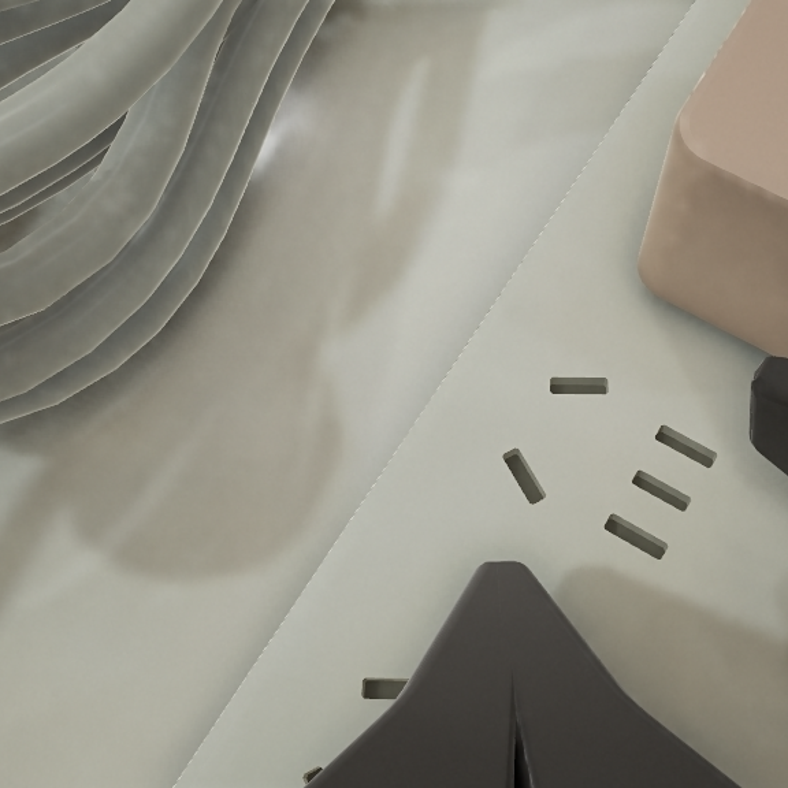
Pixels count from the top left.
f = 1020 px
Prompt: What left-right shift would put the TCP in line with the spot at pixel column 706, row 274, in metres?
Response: 0.023 m to the right.

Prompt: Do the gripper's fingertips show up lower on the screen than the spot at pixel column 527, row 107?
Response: Yes.

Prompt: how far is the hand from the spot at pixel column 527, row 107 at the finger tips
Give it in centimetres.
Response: Approx. 10.4 cm.

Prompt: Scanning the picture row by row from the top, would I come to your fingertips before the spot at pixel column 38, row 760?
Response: Yes.

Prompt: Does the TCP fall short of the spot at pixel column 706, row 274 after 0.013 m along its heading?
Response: Yes.

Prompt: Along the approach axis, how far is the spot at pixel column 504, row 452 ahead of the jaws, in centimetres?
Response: Approx. 2.4 cm.

